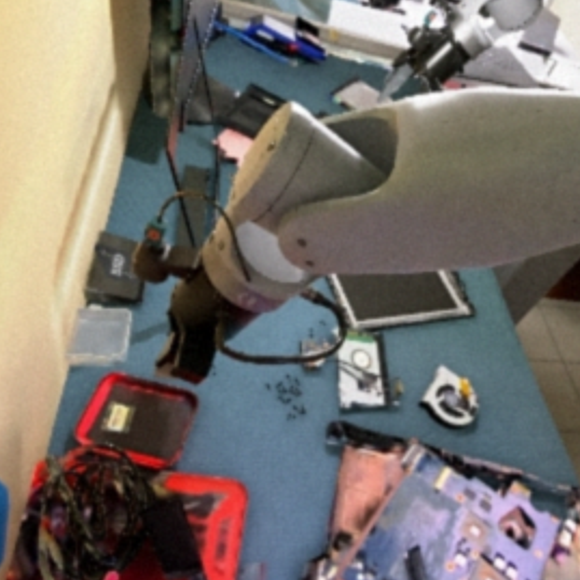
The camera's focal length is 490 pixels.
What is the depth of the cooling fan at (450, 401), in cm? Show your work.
Actual span ≈ 6.8 cm
Edge pixels: (429, 388), (474, 415)
Apparent span = sqrt((474 - 429)^2 + (415 - 388)^2) = 52 px
Depth = focal length * actual span / apparent span = 490 * 6.8 / 52 = 64.1 cm
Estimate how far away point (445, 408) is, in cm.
61.3
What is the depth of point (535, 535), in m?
0.53
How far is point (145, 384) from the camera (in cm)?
51.6
